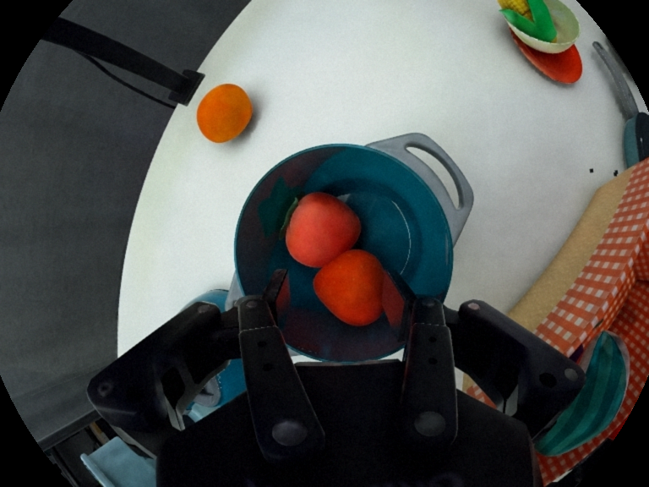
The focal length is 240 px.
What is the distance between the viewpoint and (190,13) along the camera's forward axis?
410mm

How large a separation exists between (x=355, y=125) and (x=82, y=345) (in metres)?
1.21

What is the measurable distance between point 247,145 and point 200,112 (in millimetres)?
56

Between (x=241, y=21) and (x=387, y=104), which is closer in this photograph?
(x=387, y=104)

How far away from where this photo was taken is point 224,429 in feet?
0.12

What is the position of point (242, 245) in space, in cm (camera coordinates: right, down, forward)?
(-4.7, 0.1, 13.4)

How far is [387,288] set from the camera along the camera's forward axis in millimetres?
121

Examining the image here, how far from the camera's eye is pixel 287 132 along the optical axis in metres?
0.20

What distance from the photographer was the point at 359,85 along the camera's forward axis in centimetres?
17.7

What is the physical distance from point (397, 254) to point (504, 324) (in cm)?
12.1

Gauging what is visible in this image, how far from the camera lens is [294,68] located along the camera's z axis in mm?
190

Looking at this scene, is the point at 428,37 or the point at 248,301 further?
the point at 428,37

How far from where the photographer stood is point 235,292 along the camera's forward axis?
0.437 ft

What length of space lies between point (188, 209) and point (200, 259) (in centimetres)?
5.7

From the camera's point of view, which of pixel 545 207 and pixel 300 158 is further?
pixel 545 207

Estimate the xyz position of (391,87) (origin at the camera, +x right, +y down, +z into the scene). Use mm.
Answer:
(57, -133, 171)

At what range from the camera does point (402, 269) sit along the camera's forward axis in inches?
7.22

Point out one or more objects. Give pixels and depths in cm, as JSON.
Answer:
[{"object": "red toy fruit", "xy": [347, 288], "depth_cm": 14.5}, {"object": "orange toy fruit", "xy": [220, 103], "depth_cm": 16.8}]
